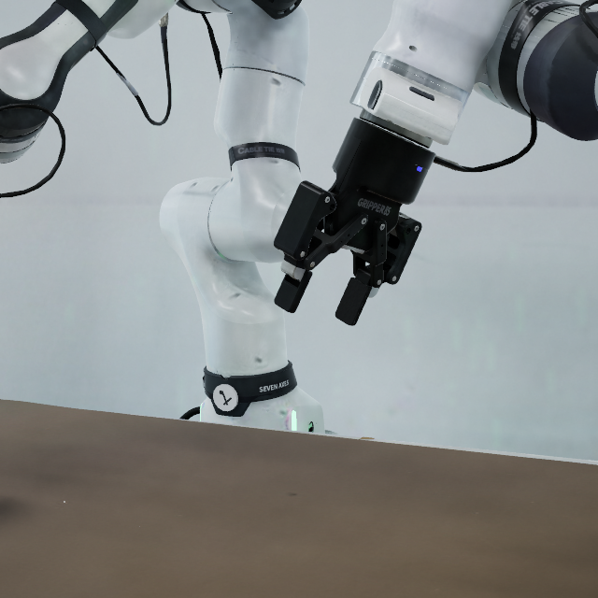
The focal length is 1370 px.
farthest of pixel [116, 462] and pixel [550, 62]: pixel [116, 462]
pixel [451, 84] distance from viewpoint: 1.1 metres
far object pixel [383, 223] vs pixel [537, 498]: pixel [537, 498]
